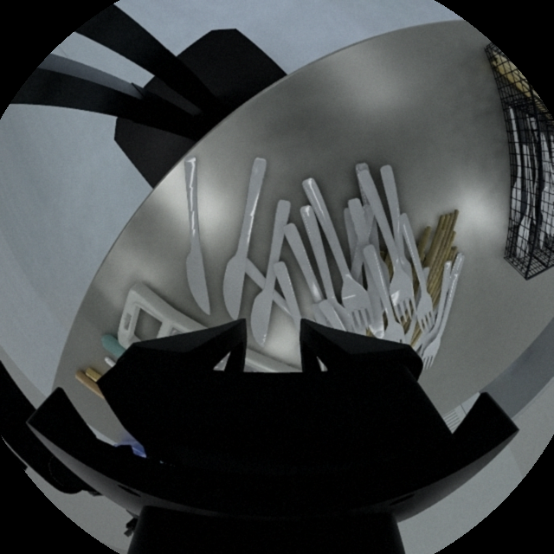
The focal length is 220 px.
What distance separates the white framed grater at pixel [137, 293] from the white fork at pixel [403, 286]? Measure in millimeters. Around 275 mm, point to point.
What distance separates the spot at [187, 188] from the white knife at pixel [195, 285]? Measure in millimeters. Around 96 mm, point to point.
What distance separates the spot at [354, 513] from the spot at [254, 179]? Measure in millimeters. Around 191 mm, point to point.
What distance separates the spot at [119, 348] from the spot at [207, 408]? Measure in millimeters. Around 319 mm, point to point.
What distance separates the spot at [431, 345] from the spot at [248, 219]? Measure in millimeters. Around 288 mm, point to point.
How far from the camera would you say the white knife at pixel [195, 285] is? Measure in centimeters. Depth: 21.2 cm.
